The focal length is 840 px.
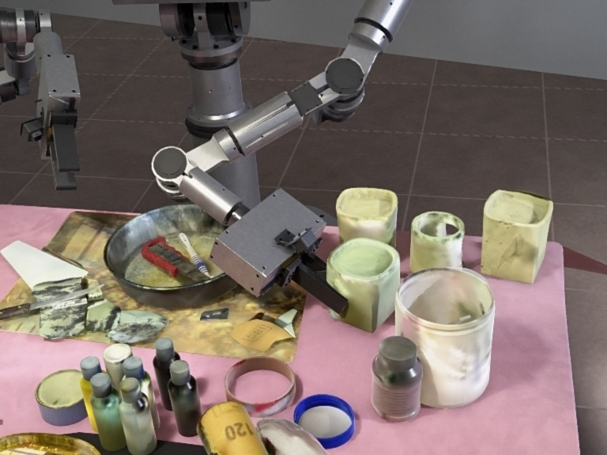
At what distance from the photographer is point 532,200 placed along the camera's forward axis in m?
1.17

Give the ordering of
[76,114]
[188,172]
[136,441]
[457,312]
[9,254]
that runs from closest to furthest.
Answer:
[136,441] → [457,312] → [188,172] → [76,114] → [9,254]

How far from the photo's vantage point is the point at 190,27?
1617 mm

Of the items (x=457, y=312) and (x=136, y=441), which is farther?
(x=457, y=312)

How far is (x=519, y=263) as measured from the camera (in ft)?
3.73

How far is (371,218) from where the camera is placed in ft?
3.76

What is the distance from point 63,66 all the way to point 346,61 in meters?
0.41

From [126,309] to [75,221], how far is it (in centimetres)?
26.6

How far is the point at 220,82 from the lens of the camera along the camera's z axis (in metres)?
1.64

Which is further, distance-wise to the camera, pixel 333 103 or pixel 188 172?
pixel 333 103

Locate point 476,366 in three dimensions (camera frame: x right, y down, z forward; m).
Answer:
(0.194, 0.157, 0.942)

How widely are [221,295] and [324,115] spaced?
1.151 feet

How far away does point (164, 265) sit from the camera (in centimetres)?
117.7

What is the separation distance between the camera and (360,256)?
3.531ft

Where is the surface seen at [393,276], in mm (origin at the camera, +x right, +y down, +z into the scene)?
(115, 62, 1060)

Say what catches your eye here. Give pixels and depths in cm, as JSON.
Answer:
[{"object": "large white container", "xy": [460, 373], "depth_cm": 93.6}, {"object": "green round candle holder", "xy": [426, 239], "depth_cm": 113.5}, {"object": "tape roll", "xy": [254, 362], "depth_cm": 103.2}, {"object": "green square candle holder", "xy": [371, 283], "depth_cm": 103.0}]

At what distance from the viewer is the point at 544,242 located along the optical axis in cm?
114.9

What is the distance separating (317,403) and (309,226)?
0.25 metres
